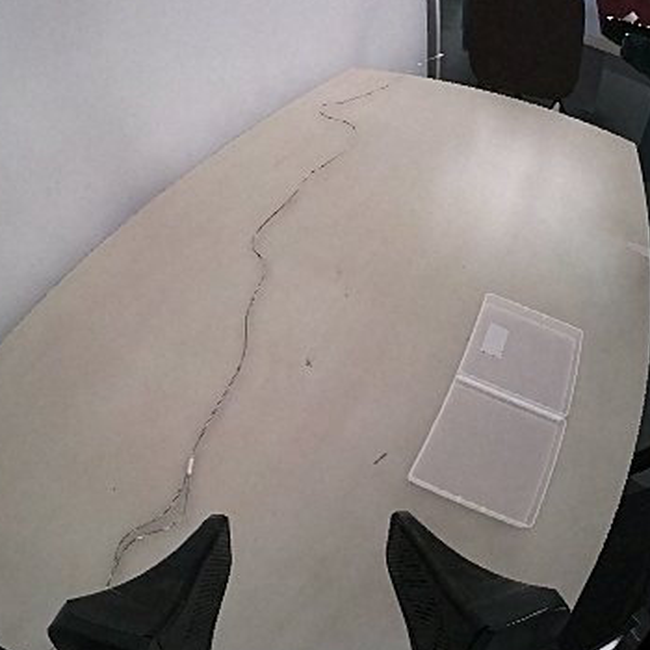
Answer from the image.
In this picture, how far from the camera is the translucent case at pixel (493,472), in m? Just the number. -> 0.248
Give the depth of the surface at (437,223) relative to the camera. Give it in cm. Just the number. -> 40.0
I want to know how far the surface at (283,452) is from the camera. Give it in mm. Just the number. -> 280
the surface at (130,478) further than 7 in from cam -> yes
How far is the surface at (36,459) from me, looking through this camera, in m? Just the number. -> 0.280
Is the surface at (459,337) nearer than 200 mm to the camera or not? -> no
